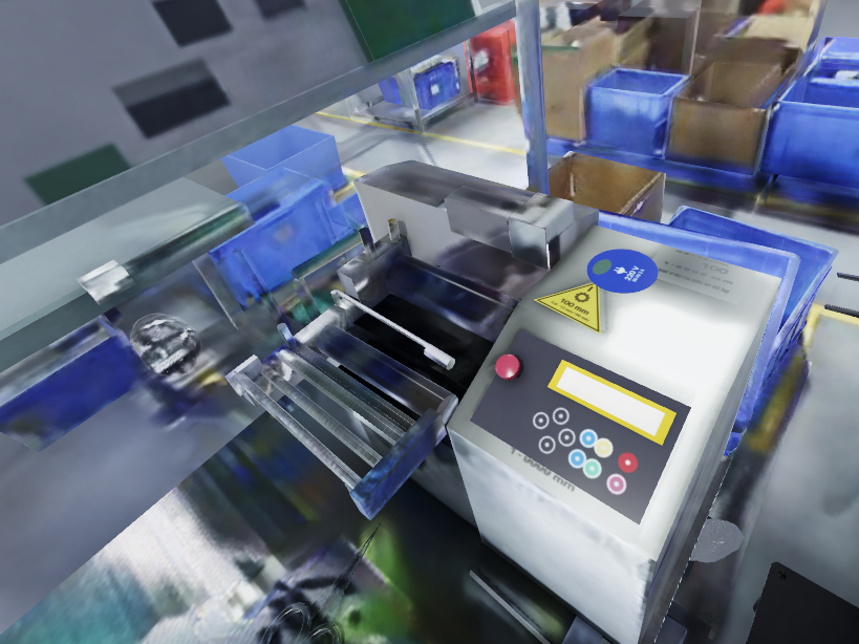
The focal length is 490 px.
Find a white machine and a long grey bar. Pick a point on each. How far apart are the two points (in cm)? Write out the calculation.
White machine: pixel (464, 346), depth ≈ 55.6 cm
Long grey bar: pixel (477, 576), depth ≈ 55.5 cm
Gap in the image plane ≈ 25.9 cm
Depth gap = 55.6 − 55.5 = 0.1 cm
Straight-line distance = √(gap in the image plane² + depth gap²) = √(25.9² + 0.1²) = 25.9 cm
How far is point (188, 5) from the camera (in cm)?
55.2
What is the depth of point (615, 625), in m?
0.463
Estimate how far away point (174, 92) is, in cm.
54.7
